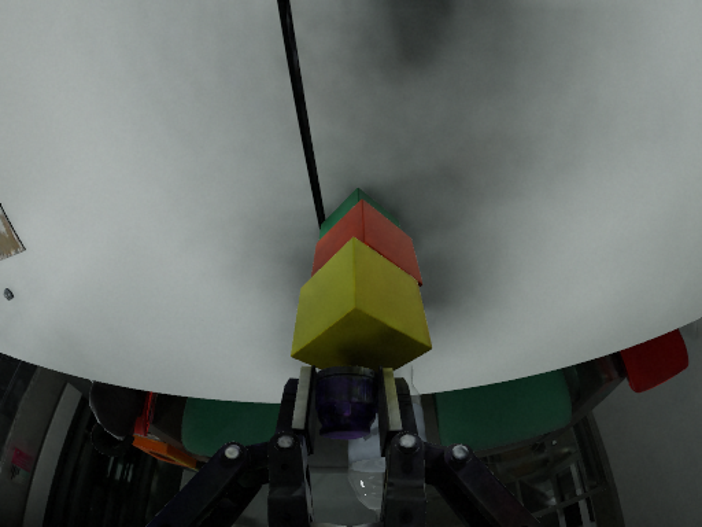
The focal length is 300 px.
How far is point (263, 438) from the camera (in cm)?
83.2
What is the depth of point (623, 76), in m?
0.157
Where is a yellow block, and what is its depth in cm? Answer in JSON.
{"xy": [353, 298], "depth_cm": 12.2}
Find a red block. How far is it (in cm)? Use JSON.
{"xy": [370, 221], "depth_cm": 18.2}
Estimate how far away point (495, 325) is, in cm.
37.2
